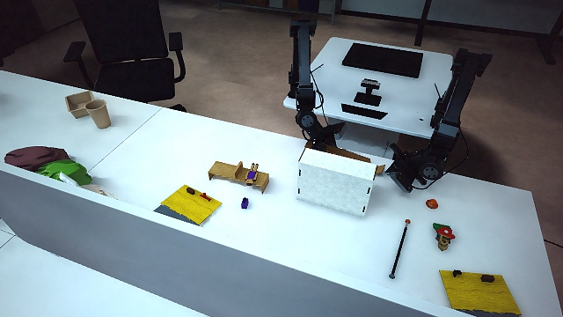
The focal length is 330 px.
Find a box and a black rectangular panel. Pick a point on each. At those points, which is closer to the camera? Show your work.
Box: at (344, 180), depth ≈ 90.8 cm
Black rectangular panel: at (364, 55), depth ≈ 174.1 cm
Comparison: 90.8 < 174.1
Closer: box
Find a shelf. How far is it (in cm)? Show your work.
Pixel: (226, 171)
Opposite edges: (209, 169), (247, 171)
Size in pixels = sqrt((247 - 209)^2 + (171 - 169)^2) = 38 px
Physical size ≈ 12.3 cm
Depth = focal length * physical size / size in pixels = 330 * 12.3 / 38 = 106.8 cm
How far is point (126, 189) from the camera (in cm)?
106.7
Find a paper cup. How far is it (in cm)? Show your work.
Pixel: (101, 111)
Opposite edges: (92, 100), (109, 126)
Size in pixels = sqrt((109 - 92)^2 + (126 - 100)^2) = 31 px
Physical size ≈ 11.5 cm
Depth = focal length * physical size / size in pixels = 330 * 11.5 / 31 = 122.4 cm
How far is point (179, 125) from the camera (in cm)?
132.6
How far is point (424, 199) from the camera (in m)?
1.04
